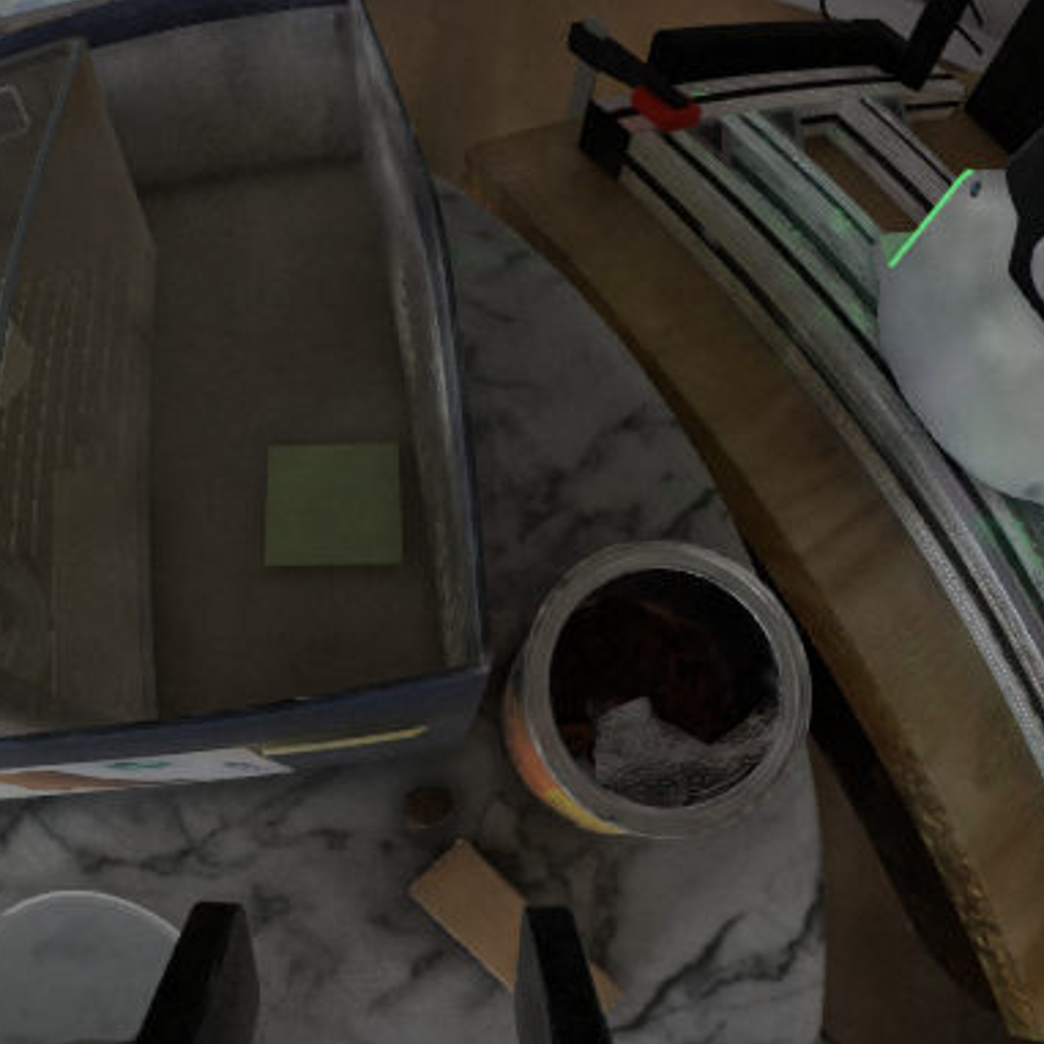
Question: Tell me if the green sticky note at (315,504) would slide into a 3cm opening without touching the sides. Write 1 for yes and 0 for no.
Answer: 0

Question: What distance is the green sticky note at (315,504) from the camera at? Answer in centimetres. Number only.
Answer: 27

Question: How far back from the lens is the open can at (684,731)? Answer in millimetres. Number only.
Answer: 233

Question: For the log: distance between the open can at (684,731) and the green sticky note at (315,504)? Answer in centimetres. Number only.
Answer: 15

